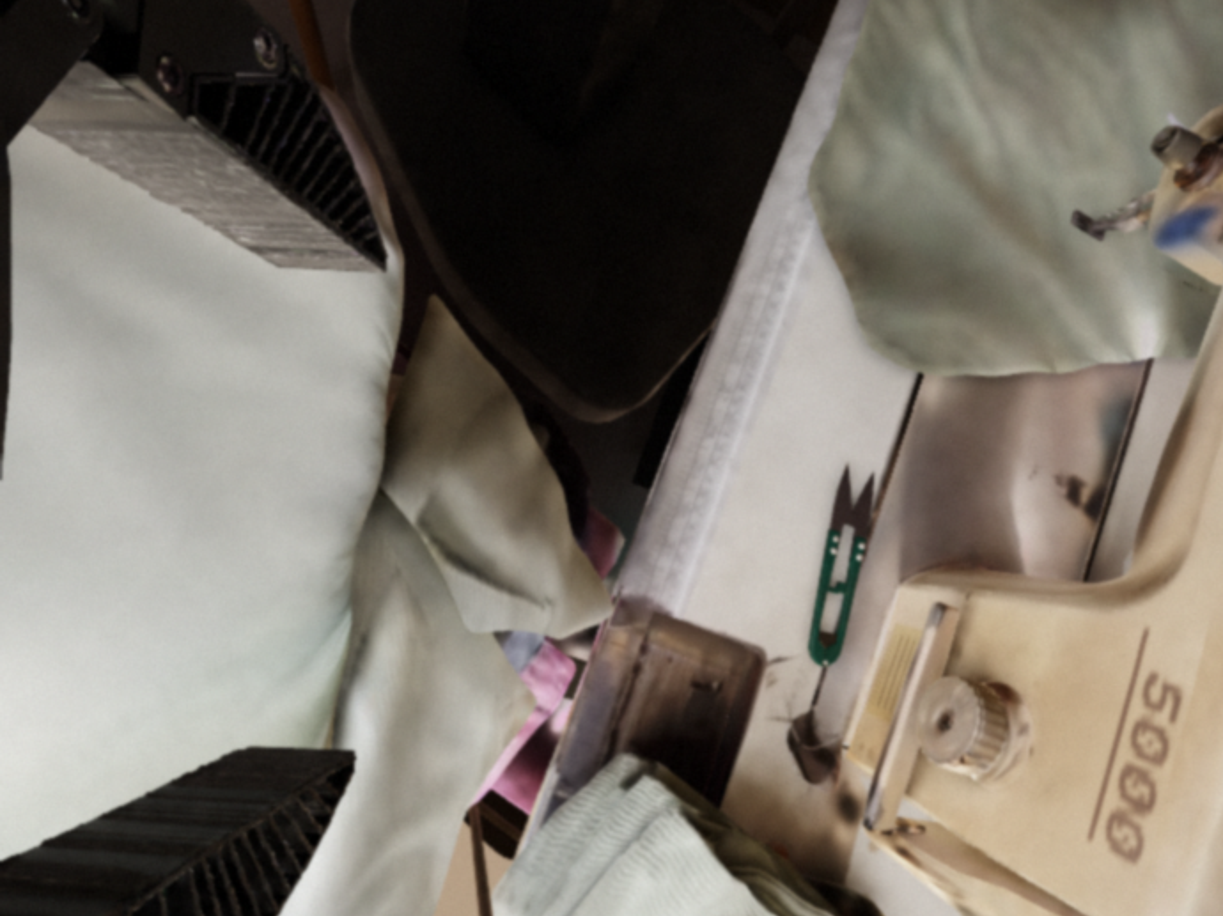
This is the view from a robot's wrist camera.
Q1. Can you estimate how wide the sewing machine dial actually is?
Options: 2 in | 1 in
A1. 2 in

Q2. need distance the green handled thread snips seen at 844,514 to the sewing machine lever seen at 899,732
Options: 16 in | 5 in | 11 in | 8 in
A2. 5 in

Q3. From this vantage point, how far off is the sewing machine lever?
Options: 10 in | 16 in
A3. 16 in

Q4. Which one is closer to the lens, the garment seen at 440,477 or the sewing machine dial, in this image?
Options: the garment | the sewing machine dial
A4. the garment

